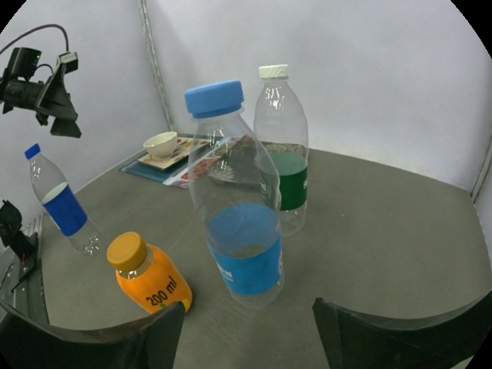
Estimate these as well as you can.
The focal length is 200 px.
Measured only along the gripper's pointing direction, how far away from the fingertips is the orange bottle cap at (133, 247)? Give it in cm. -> about 4.6 cm
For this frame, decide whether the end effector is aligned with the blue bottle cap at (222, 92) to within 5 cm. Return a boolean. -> false
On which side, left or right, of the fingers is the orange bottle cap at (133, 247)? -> left
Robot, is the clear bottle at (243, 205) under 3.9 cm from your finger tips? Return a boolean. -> false
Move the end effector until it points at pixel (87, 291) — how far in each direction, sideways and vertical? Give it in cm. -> left by 26.2 cm, down by 14.2 cm
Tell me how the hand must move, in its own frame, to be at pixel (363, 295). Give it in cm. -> right by 14.0 cm, down by 7.9 cm, forward by 4.0 cm
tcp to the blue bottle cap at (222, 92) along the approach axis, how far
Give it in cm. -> about 3.1 cm
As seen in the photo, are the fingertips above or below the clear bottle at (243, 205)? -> below
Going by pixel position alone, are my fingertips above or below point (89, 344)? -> above
